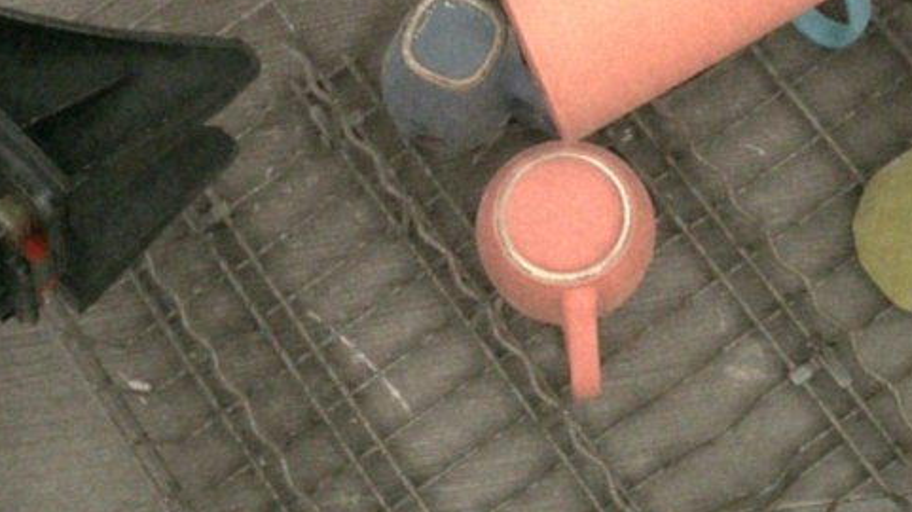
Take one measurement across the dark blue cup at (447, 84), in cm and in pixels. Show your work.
True size ≈ 7.3 cm
Opposite edges: (388, 111), (519, 52)
Apparent size = √((519 - 388)² + (111 - 52)²) = 144 px
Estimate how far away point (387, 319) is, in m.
0.616
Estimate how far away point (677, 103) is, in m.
0.618
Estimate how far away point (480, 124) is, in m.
0.576
